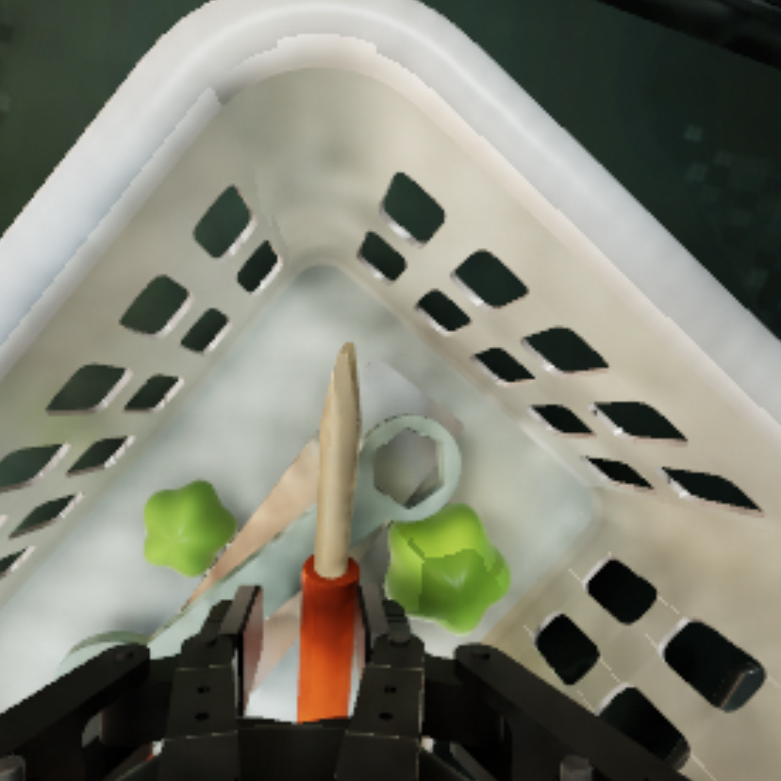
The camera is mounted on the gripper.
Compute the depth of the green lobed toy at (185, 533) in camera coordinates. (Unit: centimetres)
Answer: 20.2 centimetres.
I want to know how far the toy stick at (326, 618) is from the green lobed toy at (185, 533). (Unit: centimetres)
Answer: 5.4 centimetres.
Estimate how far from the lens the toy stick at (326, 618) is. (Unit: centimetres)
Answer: 19.3 centimetres.
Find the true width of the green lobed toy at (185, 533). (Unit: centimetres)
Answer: 3.1 centimetres.
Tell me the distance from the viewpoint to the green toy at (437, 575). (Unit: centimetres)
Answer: 19.7 centimetres.
